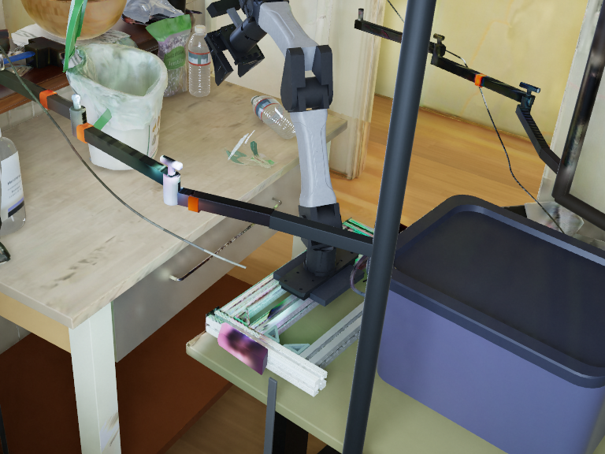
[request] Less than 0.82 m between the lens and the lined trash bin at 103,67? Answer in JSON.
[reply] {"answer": false}
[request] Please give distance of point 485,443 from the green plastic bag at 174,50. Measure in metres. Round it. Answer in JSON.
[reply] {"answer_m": 1.3}
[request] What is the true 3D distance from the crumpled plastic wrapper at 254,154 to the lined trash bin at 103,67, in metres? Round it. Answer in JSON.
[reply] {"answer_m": 0.4}
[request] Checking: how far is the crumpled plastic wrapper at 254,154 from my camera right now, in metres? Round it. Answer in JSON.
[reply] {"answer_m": 2.0}
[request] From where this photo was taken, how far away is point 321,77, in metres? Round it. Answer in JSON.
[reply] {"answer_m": 1.6}
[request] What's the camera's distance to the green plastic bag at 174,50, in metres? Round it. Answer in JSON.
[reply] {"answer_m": 2.2}
